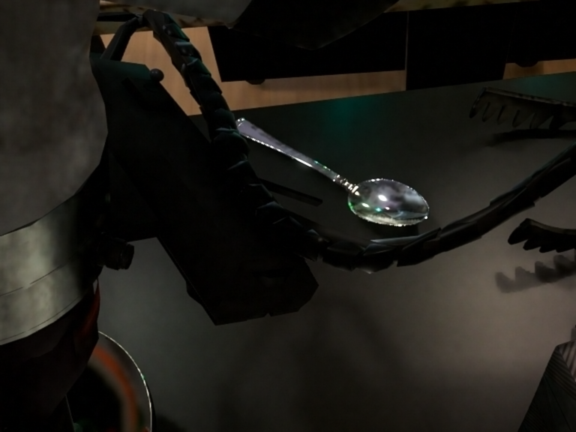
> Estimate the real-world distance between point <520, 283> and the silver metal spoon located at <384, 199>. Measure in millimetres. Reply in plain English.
It's about 98 millimeters.
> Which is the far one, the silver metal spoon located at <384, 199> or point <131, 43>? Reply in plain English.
Point <131, 43> is farther.
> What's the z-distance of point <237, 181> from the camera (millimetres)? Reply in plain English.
The camera is 254 millimeters from point <237, 181>.
